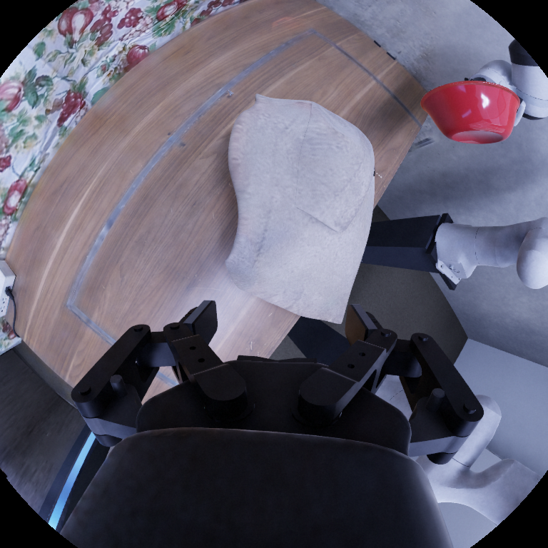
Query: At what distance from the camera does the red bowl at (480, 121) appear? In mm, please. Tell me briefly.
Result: It's roughly 154 millimetres from the lens.
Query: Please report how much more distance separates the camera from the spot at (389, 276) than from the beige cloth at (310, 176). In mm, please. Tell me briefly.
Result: My estimate is 1263 millimetres.
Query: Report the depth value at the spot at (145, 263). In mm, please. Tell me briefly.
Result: It's 427 millimetres away.
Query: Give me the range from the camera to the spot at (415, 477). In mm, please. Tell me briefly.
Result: Somewhere near 21 millimetres.
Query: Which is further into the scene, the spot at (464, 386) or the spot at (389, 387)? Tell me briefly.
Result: The farther one is the spot at (389, 387).
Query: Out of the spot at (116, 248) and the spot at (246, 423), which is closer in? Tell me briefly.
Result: The nearer one is the spot at (246, 423).
